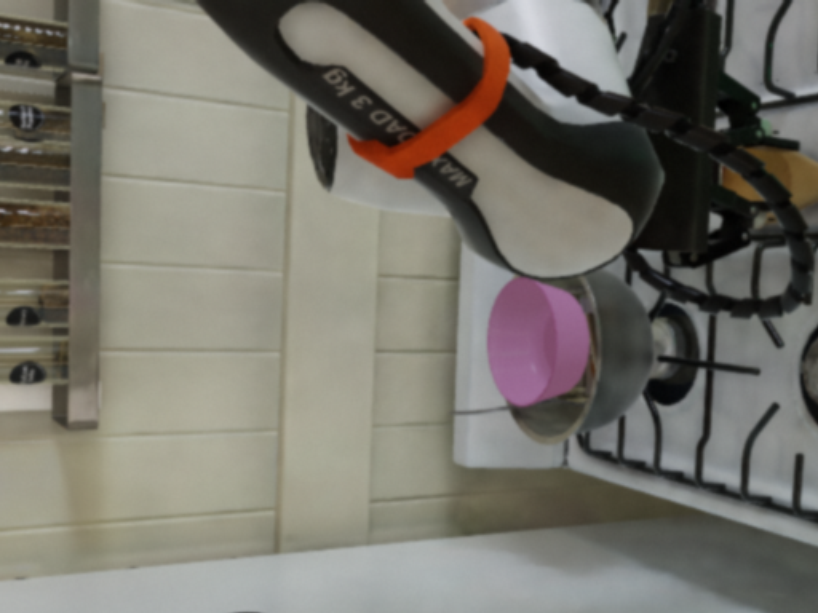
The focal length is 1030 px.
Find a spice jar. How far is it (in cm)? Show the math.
Position in the image: (50, 233)
Opposite edges: (15, 247), (16, 199)
Apparent size = √((16 - 15)² + (247 - 199)²) = 48 px
True size ≈ 4.2 cm
Depth = focal length × true size / apparent size = 1030 × 4.2 / 48 = 90.1 cm
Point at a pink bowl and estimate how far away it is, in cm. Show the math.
Position in the image: (520, 337)
Opposite edges: (538, 282), (538, 401)
Apparent size = 401 - 282 = 119 px
True size ≈ 10.7 cm
Depth = focal length × true size / apparent size = 1030 × 10.7 / 119 = 92.6 cm
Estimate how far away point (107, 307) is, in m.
0.987
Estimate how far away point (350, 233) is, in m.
1.092
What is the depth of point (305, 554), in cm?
102.3
